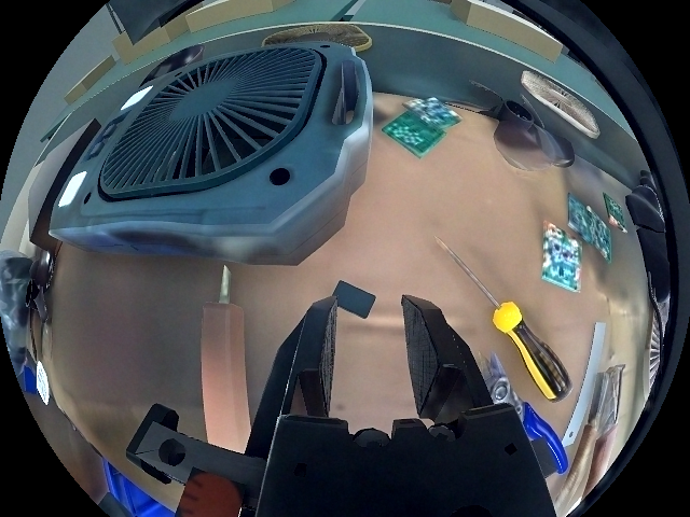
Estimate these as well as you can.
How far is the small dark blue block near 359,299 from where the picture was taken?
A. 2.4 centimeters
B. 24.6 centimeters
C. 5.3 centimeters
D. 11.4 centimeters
D
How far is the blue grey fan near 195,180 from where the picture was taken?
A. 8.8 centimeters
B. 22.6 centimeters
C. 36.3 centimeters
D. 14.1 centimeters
A
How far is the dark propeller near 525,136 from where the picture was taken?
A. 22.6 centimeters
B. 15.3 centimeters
B
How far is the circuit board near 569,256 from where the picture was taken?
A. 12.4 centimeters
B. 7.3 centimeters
A
